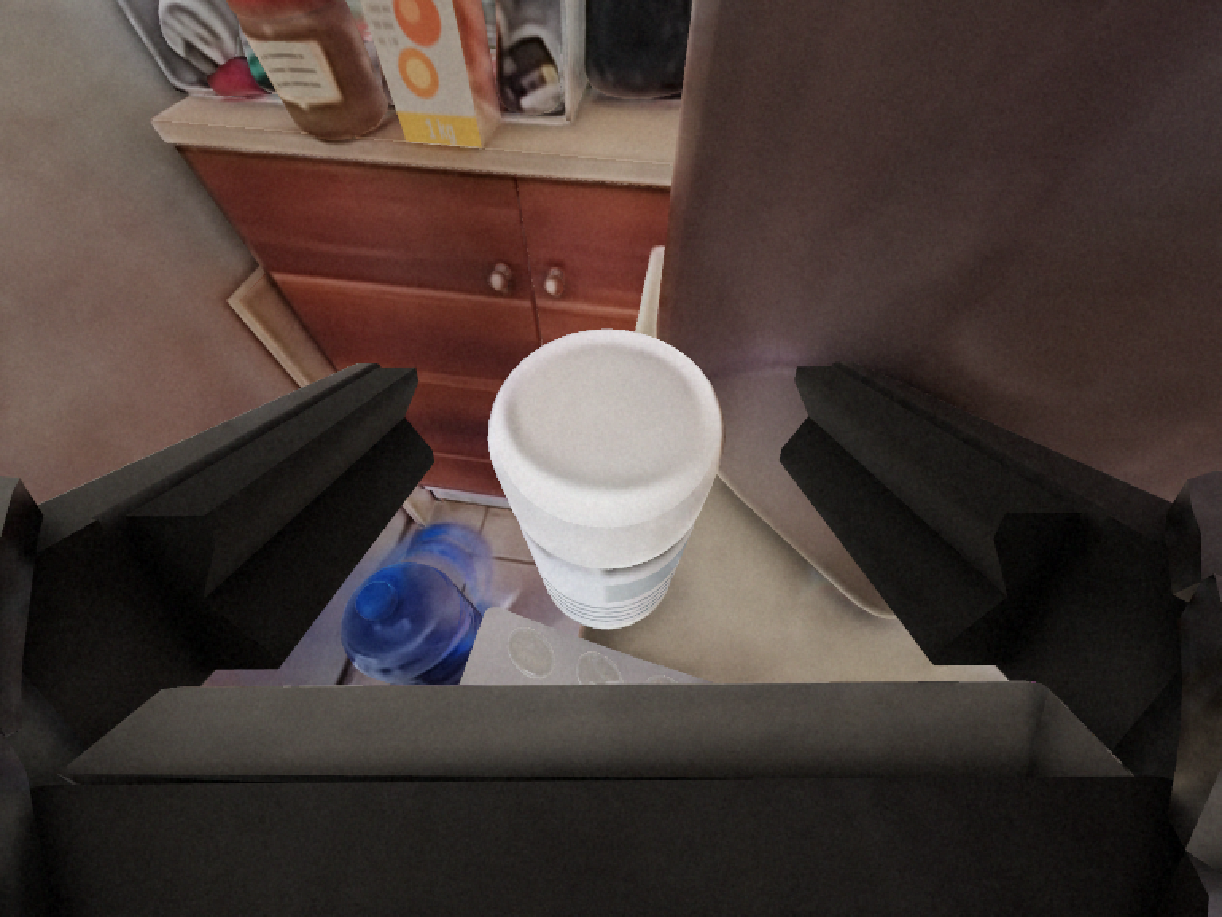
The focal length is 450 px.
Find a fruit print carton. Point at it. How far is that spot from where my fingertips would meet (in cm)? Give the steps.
Where the fingertips would meet: at (607, 394), depth ~ 10.8 cm
Fruit print carton: at (459, 83), depth ~ 35.1 cm
Forward = object depth - fingertip depth = 35.1 - 10.8 = 24.3 cm
Right of the fingertips ~ -11.8 cm
Down from the fingertips ~ -27.8 cm
Total distance = sqrt(forward**2 + right**2 + down**2) = sqrt(24.3**2 + (-11.8)**2 + (-27.8)**2) = 38.8 cm
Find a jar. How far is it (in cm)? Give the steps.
Pixel: (342, 85)
Edges: (273, 85), (365, 47)
Span in the image = sqrt((365 - 273)**2 + (85 - 47)**2) = 100 px
Real span ~ 8.0 cm
Distance from the camera = focal length * real span / span in the image = 450 * 8.0 / 100 = 36.0 cm
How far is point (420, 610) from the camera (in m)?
0.685
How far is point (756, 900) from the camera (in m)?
0.017
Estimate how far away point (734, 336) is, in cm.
14.2
